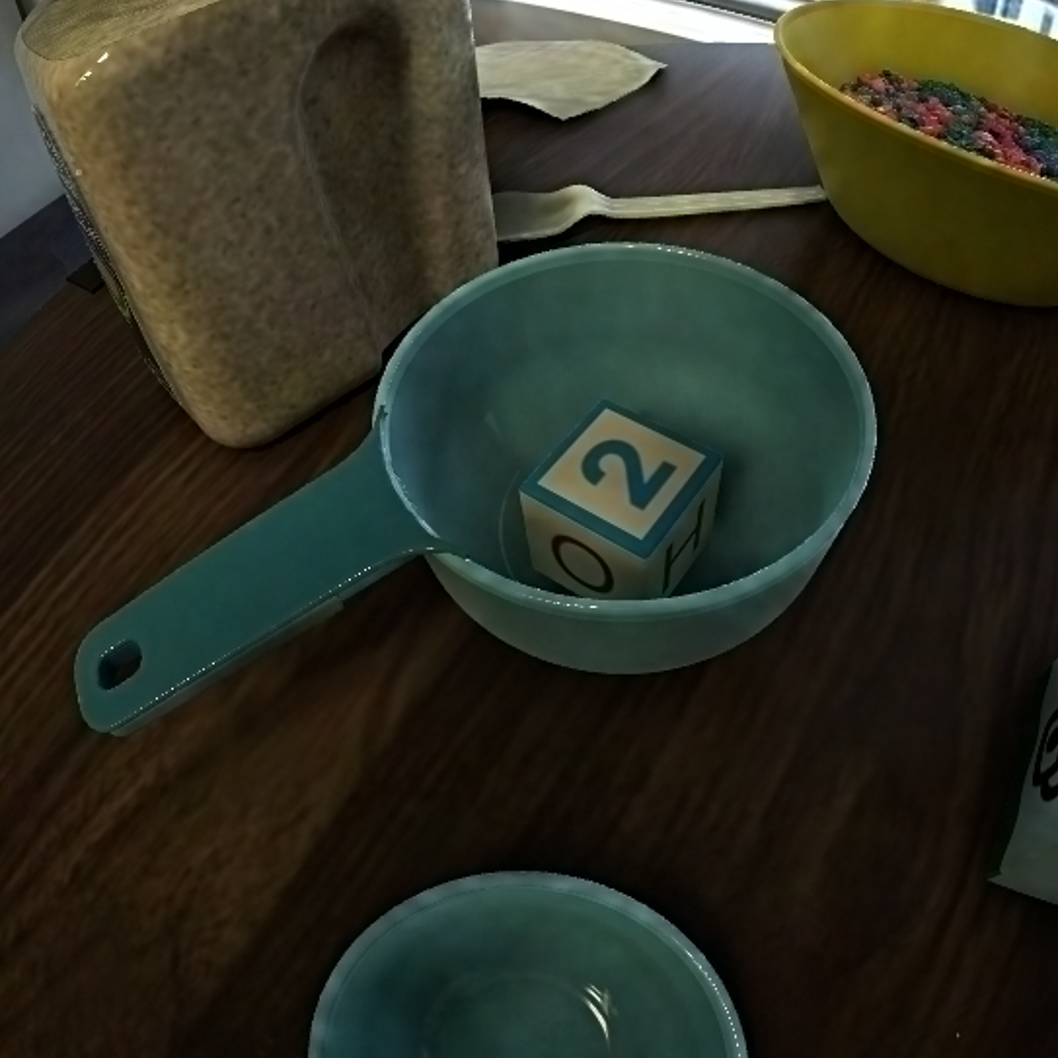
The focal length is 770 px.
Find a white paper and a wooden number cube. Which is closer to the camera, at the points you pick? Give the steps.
White paper: at (546, 69), depth ≈ 35.7 cm
Wooden number cube: at (597, 511), depth ≈ 14.8 cm
Depths: 14.8 < 35.7
Closer to the camera: wooden number cube
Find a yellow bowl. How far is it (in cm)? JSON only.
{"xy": [887, 164], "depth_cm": 20.6}
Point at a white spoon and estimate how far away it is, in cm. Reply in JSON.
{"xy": [550, 207], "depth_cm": 26.8}
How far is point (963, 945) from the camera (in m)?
0.12
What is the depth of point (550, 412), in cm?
18.4
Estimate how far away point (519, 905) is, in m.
0.11
